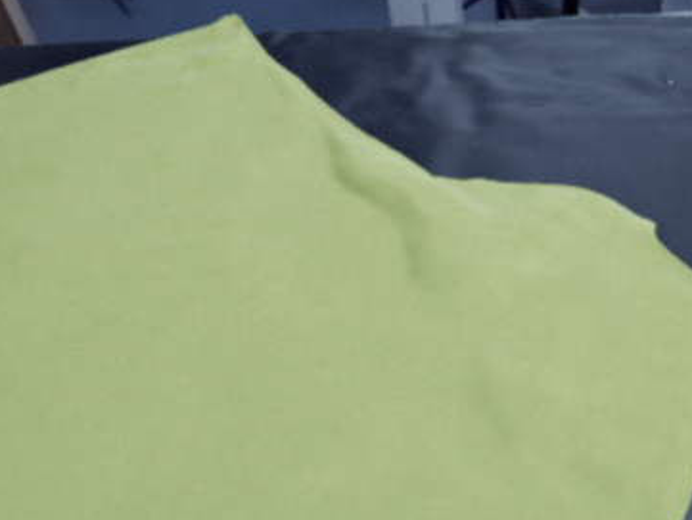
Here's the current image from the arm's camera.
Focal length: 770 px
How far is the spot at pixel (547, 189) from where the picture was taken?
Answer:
400 millimeters.
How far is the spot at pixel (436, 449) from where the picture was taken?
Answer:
274 millimeters.
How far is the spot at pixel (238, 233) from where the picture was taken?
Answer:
410 millimeters.
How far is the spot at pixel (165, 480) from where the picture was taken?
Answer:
283 millimeters.
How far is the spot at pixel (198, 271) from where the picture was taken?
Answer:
386 millimeters.
